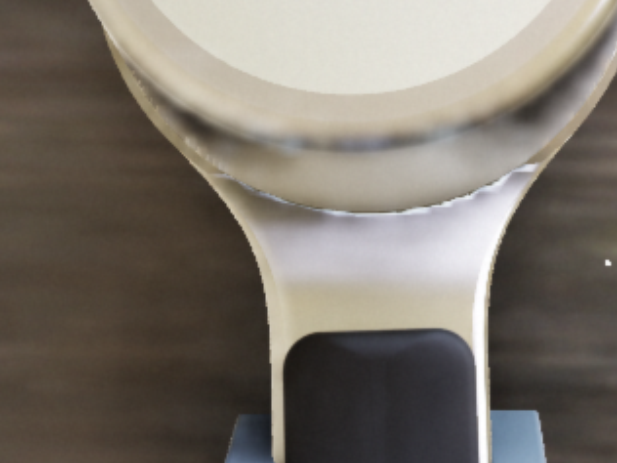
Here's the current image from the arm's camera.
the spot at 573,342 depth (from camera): 7.5 in
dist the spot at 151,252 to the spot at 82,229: 0.5 in
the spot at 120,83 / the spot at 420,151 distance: 3.1 in
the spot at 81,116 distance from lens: 7.7 in
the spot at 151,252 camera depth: 7.7 in
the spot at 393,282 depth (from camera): 6.0 in
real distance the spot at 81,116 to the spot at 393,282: 2.7 in
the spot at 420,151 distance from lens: 5.1 in
